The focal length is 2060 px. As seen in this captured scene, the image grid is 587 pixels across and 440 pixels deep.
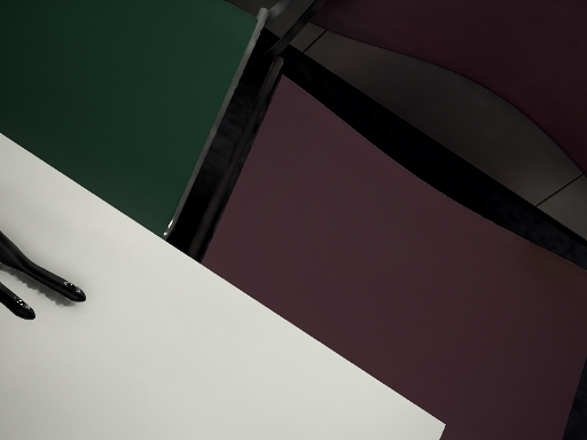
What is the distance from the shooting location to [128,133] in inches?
83.42

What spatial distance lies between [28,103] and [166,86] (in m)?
0.160

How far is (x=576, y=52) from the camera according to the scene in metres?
2.157

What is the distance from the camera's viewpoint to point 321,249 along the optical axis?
85.69 inches

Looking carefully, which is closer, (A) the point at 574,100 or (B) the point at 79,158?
(B) the point at 79,158

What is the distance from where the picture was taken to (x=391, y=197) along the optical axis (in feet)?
7.424

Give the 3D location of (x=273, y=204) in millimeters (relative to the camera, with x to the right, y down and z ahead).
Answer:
(-21, -16, 2161)

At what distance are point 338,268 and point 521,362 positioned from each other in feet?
0.756

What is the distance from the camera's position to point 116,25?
85.90 inches

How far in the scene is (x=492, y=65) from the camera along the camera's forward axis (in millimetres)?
2232

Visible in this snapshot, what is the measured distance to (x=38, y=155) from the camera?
206.6 cm

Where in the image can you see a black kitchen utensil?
[9,257]

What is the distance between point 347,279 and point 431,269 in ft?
0.374

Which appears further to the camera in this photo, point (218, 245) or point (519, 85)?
point (519, 85)

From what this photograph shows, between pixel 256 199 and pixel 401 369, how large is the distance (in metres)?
0.235

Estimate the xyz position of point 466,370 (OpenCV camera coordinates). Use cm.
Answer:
(18.4, 16.1, 220.1)

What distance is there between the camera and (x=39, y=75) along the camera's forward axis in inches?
82.97
